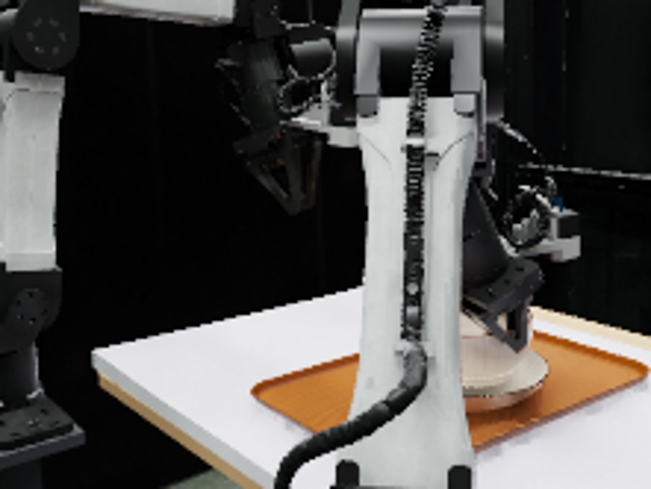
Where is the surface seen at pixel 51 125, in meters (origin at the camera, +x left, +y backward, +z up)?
(0.272, -0.844, 0.120)

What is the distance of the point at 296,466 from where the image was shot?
38.4cm

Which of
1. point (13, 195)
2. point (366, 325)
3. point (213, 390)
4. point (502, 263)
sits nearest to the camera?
point (366, 325)

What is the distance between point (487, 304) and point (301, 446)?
0.402 metres

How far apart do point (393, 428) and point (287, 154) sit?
607 millimetres

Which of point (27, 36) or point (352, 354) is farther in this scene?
point (352, 354)

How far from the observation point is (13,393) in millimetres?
858

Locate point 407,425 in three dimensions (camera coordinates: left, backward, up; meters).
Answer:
(-0.038, -0.383, -0.082)

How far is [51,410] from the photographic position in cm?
85.6

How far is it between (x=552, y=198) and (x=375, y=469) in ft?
1.564

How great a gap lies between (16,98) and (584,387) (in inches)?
25.59

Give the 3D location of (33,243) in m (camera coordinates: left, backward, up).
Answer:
(0.288, -0.849, 0.003)

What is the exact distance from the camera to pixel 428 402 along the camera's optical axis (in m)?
0.385

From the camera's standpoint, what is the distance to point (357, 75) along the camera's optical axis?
0.437 metres

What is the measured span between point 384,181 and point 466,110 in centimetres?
5.6

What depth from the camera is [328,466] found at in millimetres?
746

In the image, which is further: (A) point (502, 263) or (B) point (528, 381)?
(B) point (528, 381)

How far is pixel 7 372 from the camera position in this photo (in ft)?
2.794

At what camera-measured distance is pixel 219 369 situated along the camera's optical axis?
3.254 ft

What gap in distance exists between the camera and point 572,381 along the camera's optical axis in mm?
903

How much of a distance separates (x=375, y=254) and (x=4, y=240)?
1.777ft

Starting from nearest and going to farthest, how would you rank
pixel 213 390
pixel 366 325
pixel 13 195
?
pixel 366 325 → pixel 13 195 → pixel 213 390
